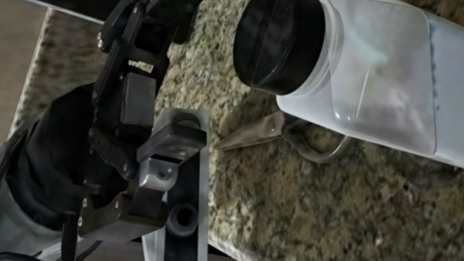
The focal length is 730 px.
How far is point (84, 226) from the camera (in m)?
0.40
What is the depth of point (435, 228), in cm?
46.0
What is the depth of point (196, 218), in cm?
49.5
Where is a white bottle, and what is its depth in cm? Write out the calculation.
Position in the image: (352, 44)
Endpoints: (363, 139), (403, 2)
Apparent span = sqrt((403 - 363)^2 + (139 - 2)^2) = 143 px
Physical span: about 7.2 cm
Depth = focal length * physical span / apparent span = 730 * 7.2 / 143 = 36.8 cm
